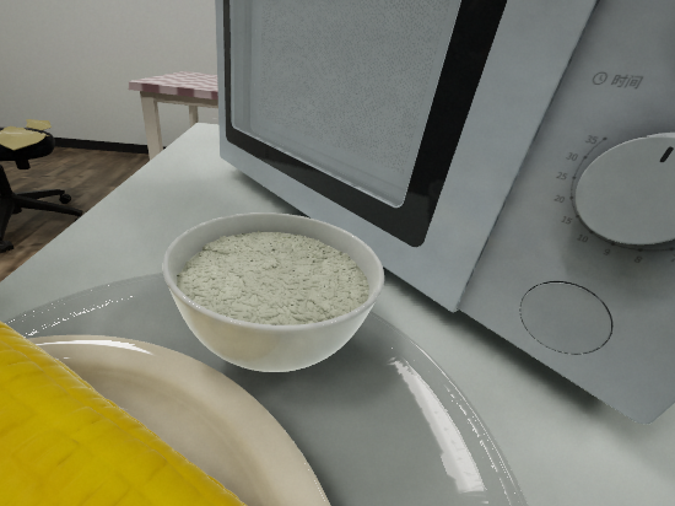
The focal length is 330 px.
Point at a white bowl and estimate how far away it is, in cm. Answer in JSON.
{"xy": [231, 339], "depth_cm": 11.8}
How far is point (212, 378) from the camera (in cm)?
13.3
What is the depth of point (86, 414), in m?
0.08
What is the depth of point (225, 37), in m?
0.34
